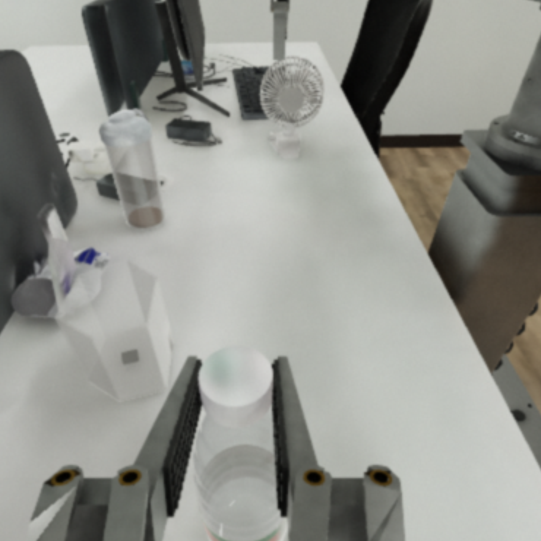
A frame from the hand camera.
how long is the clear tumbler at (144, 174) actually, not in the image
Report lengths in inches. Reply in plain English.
I'd guess 5.4 inches.
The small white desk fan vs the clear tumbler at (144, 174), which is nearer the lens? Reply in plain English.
It's the clear tumbler.
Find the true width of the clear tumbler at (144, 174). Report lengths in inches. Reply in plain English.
Close to 2.6 inches.
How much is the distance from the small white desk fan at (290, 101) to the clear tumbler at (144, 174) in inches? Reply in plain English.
Around 15.2 inches.
